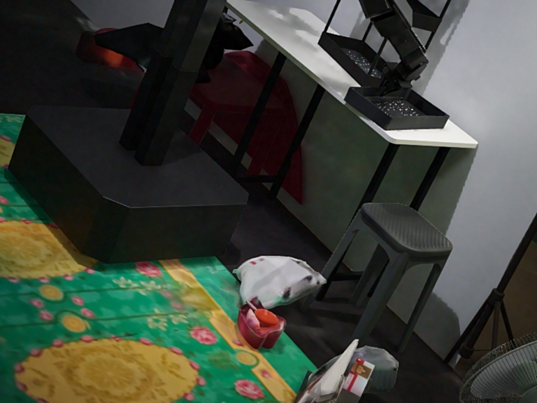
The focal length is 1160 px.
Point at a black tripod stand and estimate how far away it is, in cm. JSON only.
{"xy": [489, 308], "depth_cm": 376.0}
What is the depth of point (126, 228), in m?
3.510
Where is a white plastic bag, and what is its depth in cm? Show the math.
Pixel: (261, 283)
Endpoints: (239, 289), (313, 270)
Size in pixels = sqrt((313 - 239)**2 + (289 - 270)**2) = 76 px
Physical size ~ 24.6 cm
Distance = focal length * physical size / size in pixels = 1160 * 24.6 / 76 = 375.5 cm
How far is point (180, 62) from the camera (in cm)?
360.2
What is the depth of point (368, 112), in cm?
361.5
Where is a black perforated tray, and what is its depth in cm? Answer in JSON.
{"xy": [355, 96], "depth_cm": 364.4}
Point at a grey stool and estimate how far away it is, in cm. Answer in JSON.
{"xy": [417, 240], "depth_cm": 362.8}
